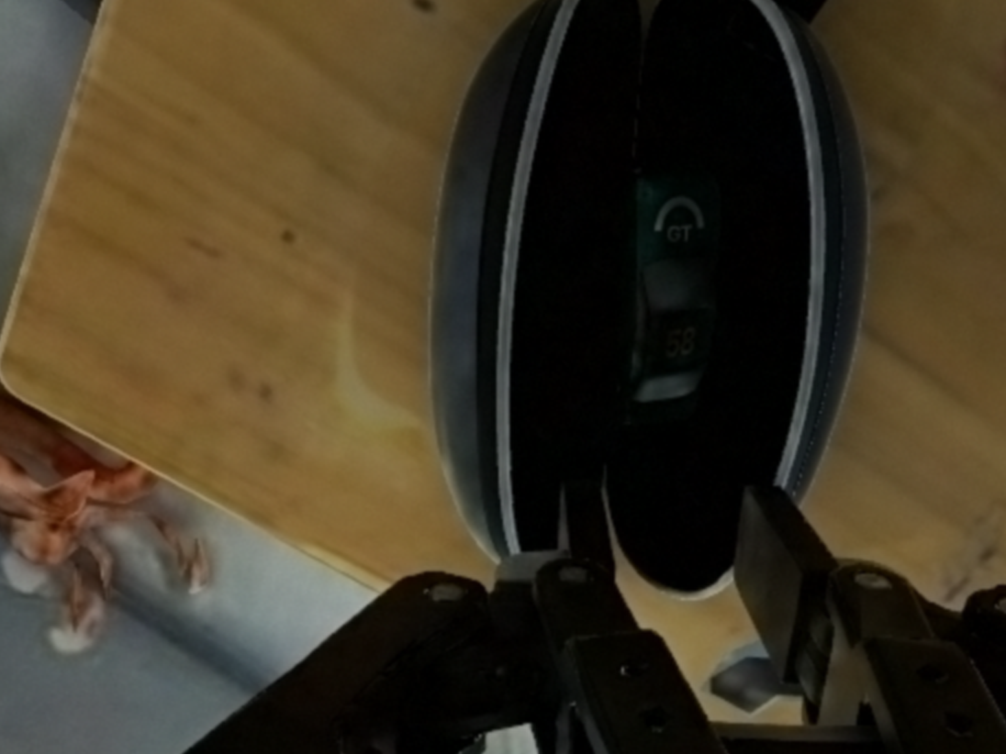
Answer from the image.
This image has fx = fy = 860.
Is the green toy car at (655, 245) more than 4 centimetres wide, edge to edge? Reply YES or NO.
NO

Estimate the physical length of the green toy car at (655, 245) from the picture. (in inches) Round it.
About 3 inches.

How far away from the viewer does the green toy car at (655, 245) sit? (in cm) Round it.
22 centimetres from the camera.

